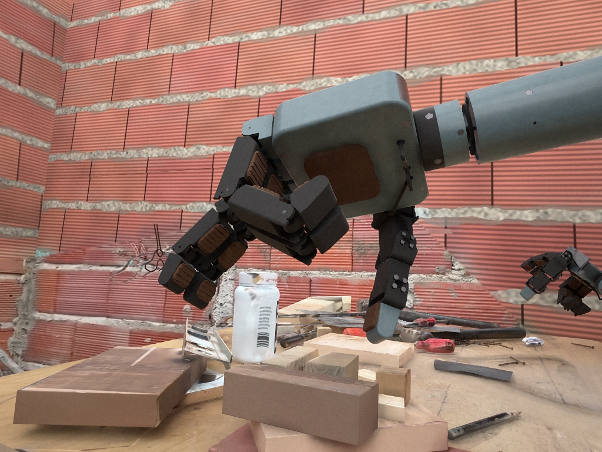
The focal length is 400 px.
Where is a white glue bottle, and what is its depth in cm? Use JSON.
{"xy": [255, 307], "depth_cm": 63.1}
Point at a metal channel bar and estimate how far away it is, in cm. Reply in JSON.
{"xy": [217, 342], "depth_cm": 64.1}
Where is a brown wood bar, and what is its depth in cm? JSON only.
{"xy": [288, 409], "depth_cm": 29.8}
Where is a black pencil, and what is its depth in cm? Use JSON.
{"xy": [512, 415], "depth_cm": 42.4}
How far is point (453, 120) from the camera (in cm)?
24.9
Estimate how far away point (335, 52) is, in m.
1.438
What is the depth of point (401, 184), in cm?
29.1
